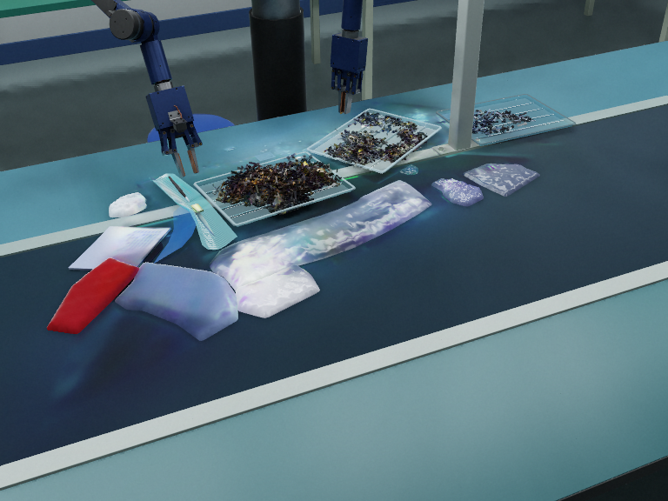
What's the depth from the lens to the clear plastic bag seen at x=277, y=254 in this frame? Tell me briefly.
Roughly 1.7 m from the viewpoint.
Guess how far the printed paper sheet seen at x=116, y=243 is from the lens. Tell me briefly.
1.7 m or so.
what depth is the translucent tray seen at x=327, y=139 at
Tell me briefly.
That's 2.1 m.
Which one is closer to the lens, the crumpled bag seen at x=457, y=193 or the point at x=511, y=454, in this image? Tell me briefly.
The closer one is the point at x=511, y=454.
